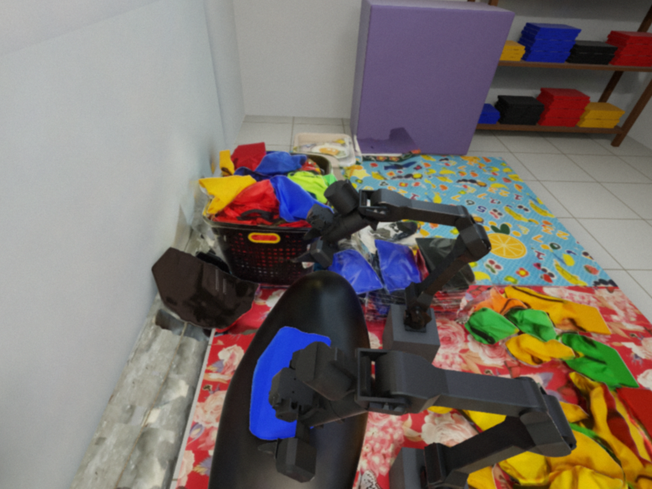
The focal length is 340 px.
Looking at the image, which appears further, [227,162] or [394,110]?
[394,110]

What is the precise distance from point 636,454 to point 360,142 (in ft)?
6.399

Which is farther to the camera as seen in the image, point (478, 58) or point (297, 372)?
point (478, 58)

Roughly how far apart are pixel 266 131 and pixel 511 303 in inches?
80.29

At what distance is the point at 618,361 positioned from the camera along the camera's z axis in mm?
1172

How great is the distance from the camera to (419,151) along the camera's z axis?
7.699 ft

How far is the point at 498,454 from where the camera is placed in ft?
1.832

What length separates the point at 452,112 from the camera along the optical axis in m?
2.177

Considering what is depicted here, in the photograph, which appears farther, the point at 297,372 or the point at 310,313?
the point at 310,313

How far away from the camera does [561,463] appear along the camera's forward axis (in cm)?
88.6

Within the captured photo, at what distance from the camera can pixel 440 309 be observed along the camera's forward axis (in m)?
1.302

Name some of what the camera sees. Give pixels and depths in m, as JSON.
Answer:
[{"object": "black perforated basket", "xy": [295, 231], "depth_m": 1.150}, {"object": "yellow cloth", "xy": [223, 193], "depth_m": 1.154}, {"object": "green cloth", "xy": [484, 330], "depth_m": 1.239}]

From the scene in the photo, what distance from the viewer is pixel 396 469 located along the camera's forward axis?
83.5cm

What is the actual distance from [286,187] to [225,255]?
0.353m

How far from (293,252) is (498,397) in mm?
884

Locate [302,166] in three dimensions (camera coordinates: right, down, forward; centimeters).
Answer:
(-9.9, -32.0, 139.1)

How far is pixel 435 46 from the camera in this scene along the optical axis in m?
1.928

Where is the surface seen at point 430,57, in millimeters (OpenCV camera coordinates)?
(601, -1076, 1962)
